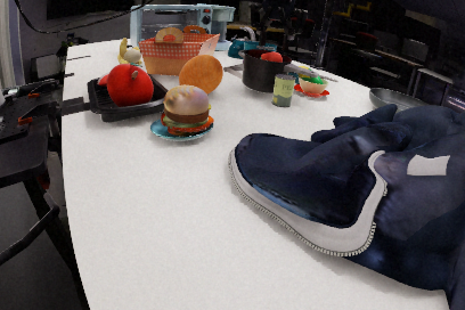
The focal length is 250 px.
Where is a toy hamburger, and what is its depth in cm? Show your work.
Location: (190, 106)
Edges: (178, 85), (191, 135)
Span in the image = sqrt((191 - 178)^2 + (135 - 85)^2) = 52 px
Real span ≈ 7.5 cm
Distance from the camera = focal length * real span / span in the image = 250 * 7.5 / 52 = 36.1 cm
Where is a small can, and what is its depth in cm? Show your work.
Location: (282, 90)
Edges: (280, 107), (286, 74)
Span in the image = sqrt((286 - 280)^2 + (107 - 74)^2) = 34 px
Real span ≈ 7.1 cm
Distance from the camera = focal length * real span / span in the image = 250 * 7.1 / 34 = 52.2 cm
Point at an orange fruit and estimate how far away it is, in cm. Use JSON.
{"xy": [197, 67], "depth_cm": 47.0}
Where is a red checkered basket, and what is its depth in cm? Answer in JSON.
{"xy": [158, 52], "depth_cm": 60.6}
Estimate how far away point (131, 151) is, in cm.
31.7
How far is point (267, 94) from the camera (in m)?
0.593
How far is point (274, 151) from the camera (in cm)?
29.9
